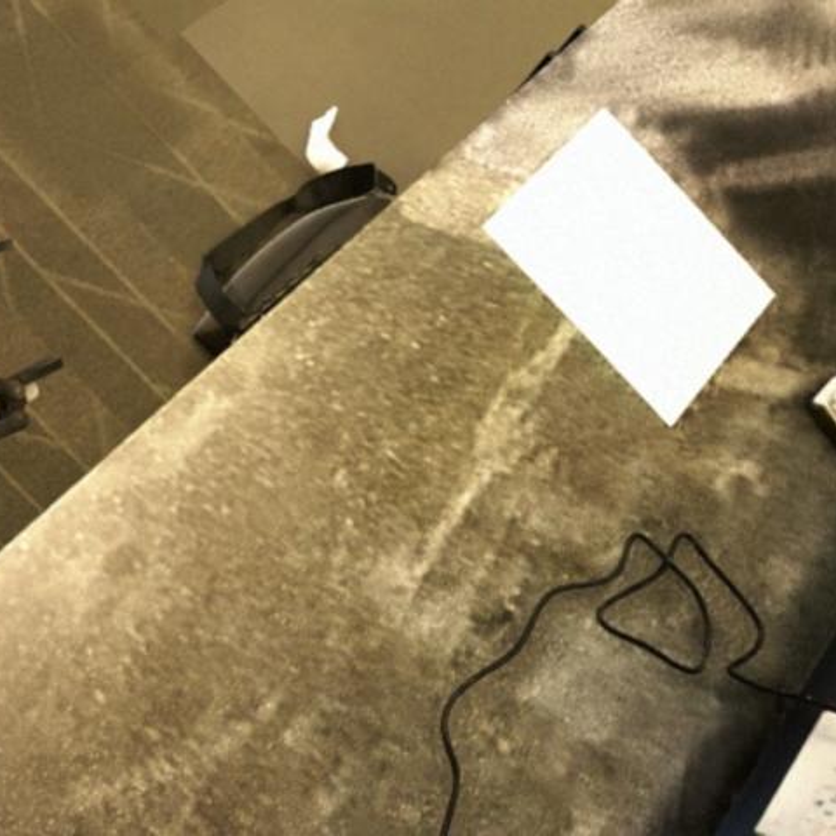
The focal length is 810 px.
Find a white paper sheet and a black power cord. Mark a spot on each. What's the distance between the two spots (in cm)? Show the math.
White paper sheet: pixel (681, 323), depth ≈ 85.8 cm
Black power cord: pixel (673, 664), depth ≈ 75.7 cm
Offset across the image ≈ 33.5 cm
Depth offset = 85.8 - 75.7 = 10.1 cm
Straight-line distance = sqrt(offset across the image^2 + depth offset^2) = sqrt(33.5^2 + 10.1^2) = 35.0 cm
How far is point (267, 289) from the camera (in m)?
1.424
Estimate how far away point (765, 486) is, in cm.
84.4
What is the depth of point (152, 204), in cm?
164.9
